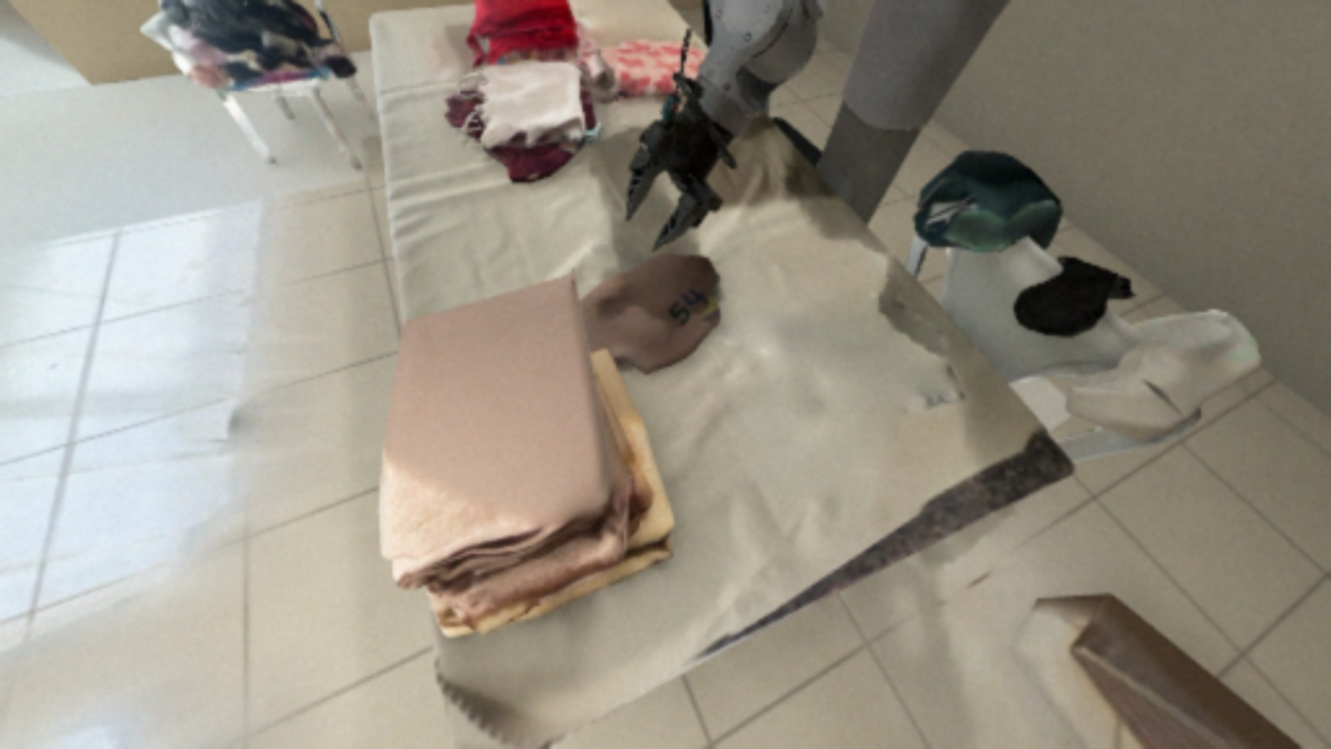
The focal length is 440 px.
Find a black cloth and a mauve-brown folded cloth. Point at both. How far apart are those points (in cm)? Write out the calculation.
Black cloth: at (1072, 302), depth: about 47.6 cm
Mauve-brown folded cloth: at (484, 469), depth: about 29.9 cm
Gap across the image: about 58.6 cm
Depth gap = 47.6 - 29.9 = 17.7 cm
Distance = sqrt(gap across the image^2 + depth gap^2) = sqrt(58.6^2 + 17.7^2) = 61.2 cm
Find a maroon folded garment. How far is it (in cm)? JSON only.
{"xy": [523, 170], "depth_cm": 77.1}
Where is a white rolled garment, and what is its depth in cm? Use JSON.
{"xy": [1160, 375], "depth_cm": 42.5}
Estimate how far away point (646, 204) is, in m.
0.770
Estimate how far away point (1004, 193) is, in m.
0.523
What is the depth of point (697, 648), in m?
0.429
